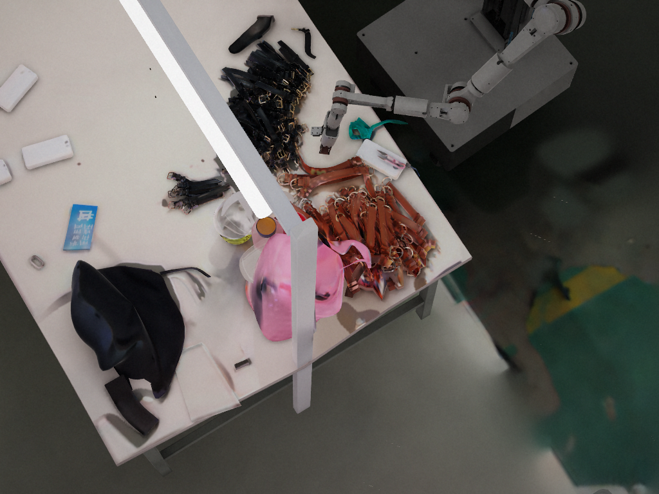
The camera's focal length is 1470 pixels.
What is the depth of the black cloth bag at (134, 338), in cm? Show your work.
Physical size ≈ 35.3 cm
Edge pixels: (70, 315), (180, 355)
Size in the image = sqrt((180 - 70)^2 + (355 - 315)^2) = 117 px
Distance from the camera = focal length * physical size / size in the image = 1470 * 35.3 / 117 = 443.5 cm
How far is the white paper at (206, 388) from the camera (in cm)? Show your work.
Physical size ≈ 22.2 cm
Edge pixels: (192, 346), (216, 414)
Size in the image = sqrt((216 - 192)^2 + (414 - 346)^2) = 72 px
Distance from the camera = focal length * physical size / size in the image = 1470 * 22.2 / 72 = 453.2 cm
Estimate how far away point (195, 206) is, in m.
4.57
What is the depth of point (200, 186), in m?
4.59
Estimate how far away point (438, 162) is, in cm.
533.1
